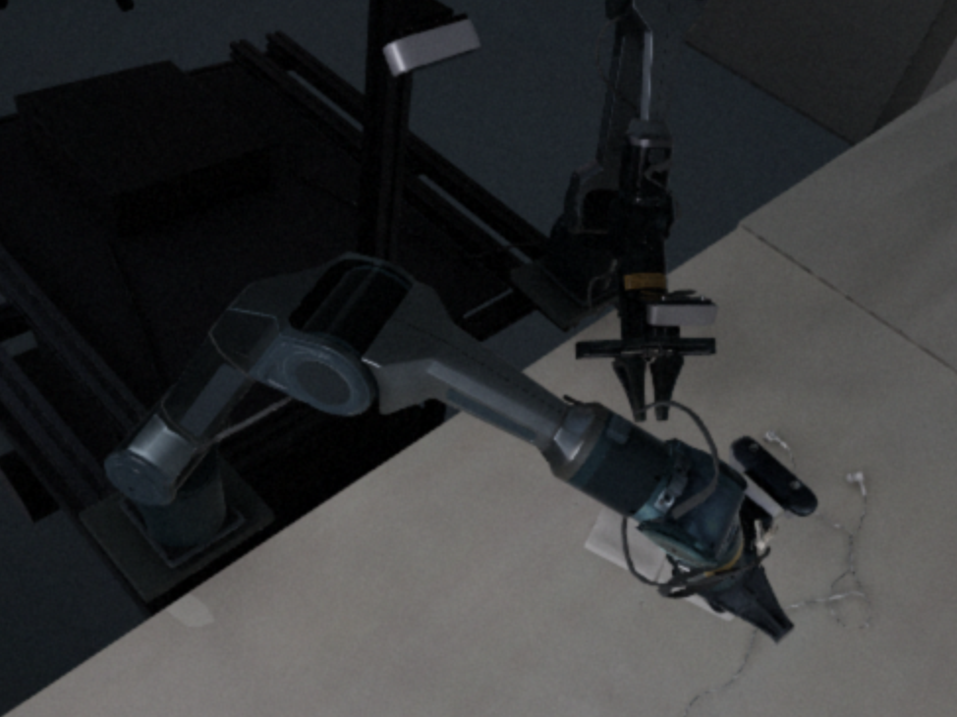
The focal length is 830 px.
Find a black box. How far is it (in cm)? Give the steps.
Location: (116, 162)
Endpoints: (57, 170), (231, 112)
Size in pixels = sqrt((231 - 57)^2 + (170 - 112)^2) = 183 px
Actual size: about 24.6 cm
Distance from the camera = focal length * actual size / size in pixels = 830 * 24.6 / 183 = 111.6 cm
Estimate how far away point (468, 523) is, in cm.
92.3
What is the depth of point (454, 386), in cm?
51.8
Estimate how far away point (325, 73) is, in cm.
143.3
